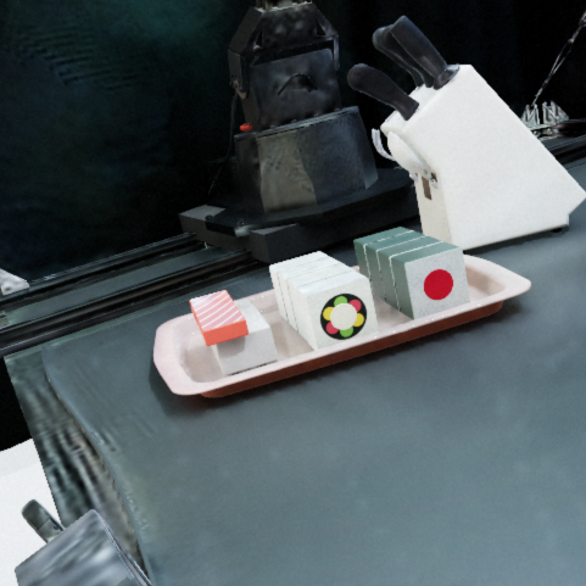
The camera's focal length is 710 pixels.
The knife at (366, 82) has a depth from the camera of 0.510 m.
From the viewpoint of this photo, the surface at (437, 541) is 0.242 m away.
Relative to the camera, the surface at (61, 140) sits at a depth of 0.739 m.
